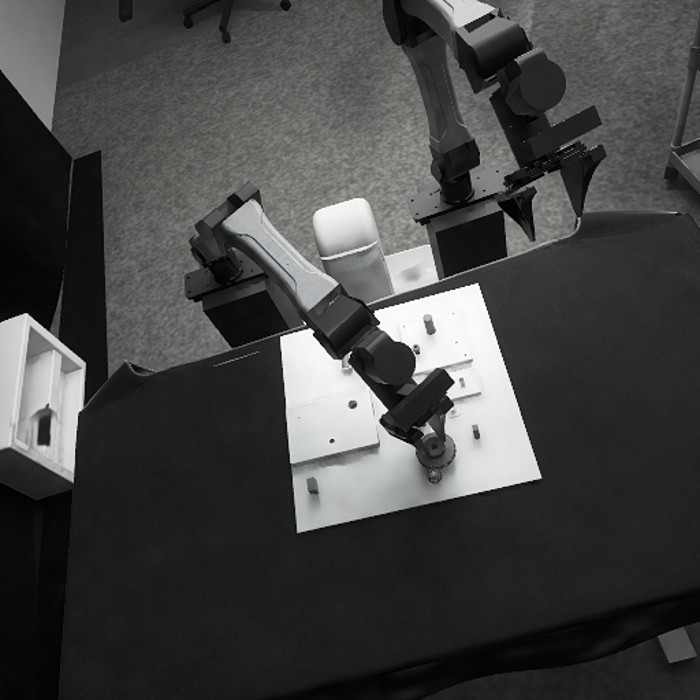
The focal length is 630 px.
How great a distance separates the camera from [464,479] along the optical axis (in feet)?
3.189

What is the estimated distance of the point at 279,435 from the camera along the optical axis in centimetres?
110.4

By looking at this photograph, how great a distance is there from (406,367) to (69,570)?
0.695 meters

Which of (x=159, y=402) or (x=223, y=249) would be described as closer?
(x=223, y=249)

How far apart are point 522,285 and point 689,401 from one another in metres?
0.335

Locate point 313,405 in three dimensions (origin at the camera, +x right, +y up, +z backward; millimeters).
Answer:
(-63, -96, -1095)

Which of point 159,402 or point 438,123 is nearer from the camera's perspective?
point 438,123

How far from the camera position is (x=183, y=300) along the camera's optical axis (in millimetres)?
2456

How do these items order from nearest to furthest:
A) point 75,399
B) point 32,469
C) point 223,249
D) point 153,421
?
point 223,249 < point 153,421 < point 32,469 < point 75,399

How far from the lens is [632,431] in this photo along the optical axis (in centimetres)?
95.0

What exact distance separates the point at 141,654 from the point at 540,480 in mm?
658

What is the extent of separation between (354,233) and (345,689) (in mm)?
832

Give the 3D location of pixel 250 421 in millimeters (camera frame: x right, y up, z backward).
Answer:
(-177, -128, -1134)

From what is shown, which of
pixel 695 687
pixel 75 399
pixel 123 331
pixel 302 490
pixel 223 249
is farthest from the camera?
pixel 123 331

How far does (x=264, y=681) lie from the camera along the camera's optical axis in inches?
35.32

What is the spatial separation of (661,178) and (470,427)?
1.619 m

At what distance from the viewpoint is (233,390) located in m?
1.181

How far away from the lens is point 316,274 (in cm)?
87.8

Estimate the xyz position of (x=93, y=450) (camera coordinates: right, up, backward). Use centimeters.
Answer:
(-48.1, -18.9, -119.0)

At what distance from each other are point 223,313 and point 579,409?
0.730 meters

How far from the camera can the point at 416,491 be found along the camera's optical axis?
38.63 inches

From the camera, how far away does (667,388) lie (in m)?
0.971

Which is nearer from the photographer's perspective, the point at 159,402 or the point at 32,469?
the point at 159,402
